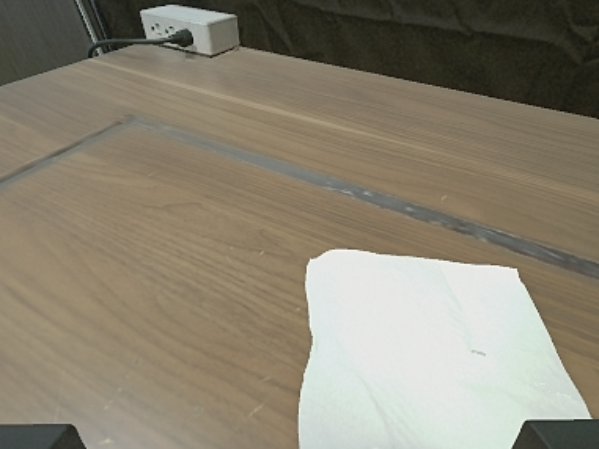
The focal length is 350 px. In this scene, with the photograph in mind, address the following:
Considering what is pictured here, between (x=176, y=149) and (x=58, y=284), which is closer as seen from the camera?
(x=58, y=284)

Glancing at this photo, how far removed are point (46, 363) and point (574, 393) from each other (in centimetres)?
27.1

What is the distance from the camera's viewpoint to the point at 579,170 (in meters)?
0.310

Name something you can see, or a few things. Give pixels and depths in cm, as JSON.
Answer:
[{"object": "white power strip box", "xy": [214, 25], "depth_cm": 52.3}]

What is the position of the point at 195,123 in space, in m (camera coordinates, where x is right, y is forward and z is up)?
(-0.112, 0.386, 0.110)

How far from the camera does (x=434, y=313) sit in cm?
20.1

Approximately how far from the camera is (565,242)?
0.797 feet

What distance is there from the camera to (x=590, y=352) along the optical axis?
0.595 feet

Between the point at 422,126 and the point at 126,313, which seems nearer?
the point at 126,313

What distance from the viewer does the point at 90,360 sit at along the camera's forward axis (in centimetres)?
18.7

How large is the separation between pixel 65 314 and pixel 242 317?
0.104 m

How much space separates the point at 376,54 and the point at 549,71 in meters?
0.210

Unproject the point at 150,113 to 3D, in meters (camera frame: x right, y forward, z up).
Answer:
(-0.168, 0.404, 0.125)

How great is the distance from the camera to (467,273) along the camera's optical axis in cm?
22.2

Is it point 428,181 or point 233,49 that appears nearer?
point 428,181

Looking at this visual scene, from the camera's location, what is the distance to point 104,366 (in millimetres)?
185

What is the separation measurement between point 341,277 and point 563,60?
0.378 metres

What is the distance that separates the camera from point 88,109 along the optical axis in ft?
1.357
